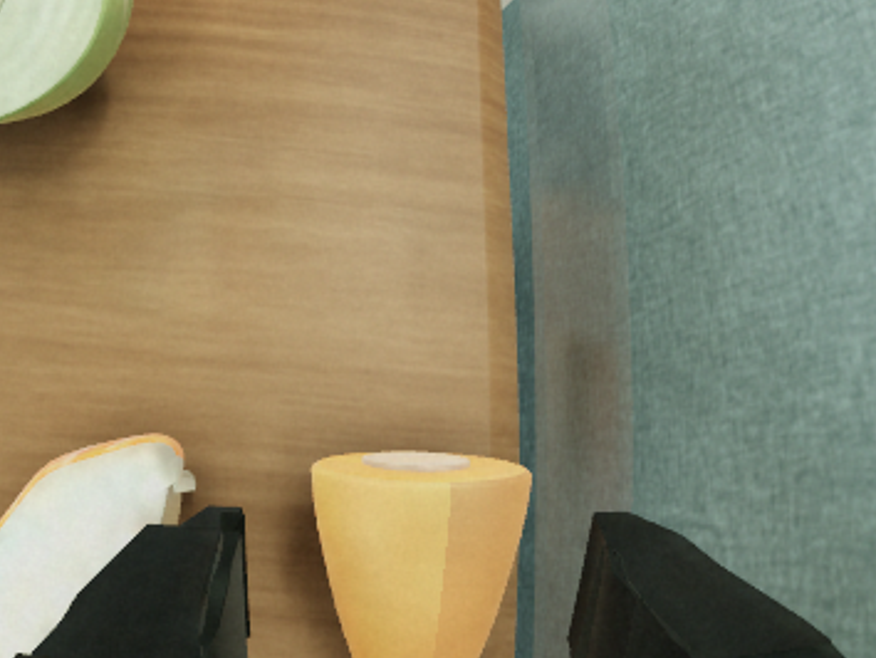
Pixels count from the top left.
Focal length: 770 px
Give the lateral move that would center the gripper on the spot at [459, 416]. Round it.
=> Right: 1cm.
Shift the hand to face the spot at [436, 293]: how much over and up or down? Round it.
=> Right: 0cm / up: 3cm.
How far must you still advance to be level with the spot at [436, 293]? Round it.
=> 6cm.
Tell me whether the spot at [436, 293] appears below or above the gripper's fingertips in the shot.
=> Above.
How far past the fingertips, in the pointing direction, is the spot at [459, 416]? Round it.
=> 5cm.
